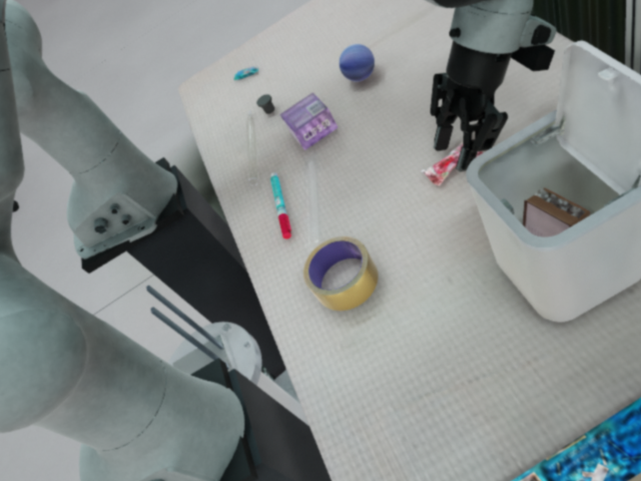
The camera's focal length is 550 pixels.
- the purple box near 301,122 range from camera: 36 in
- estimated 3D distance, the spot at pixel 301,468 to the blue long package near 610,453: 17 in
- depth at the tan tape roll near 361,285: 28 in
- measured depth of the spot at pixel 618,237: 20 in
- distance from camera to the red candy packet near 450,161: 31 in
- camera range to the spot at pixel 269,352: 54 in
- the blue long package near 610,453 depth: 18 in
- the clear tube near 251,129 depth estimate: 40 in
